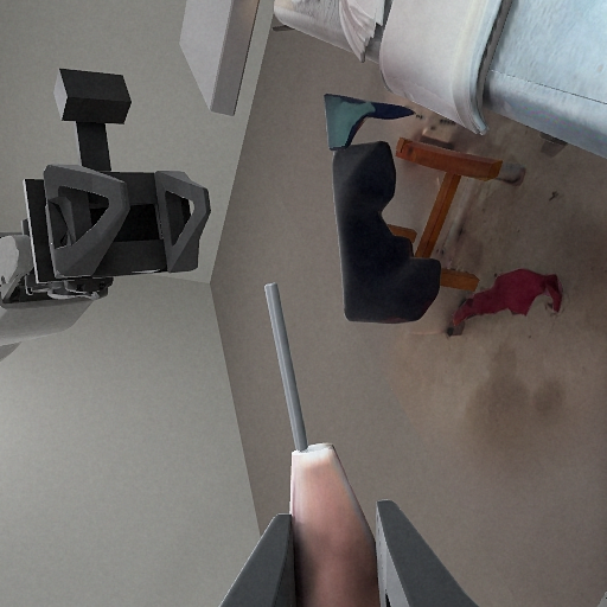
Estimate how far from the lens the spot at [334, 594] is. About 10.5 cm.
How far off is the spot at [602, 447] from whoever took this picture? About 110.2 cm.
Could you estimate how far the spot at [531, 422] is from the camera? About 128.4 cm.
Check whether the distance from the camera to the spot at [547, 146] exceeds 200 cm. No.
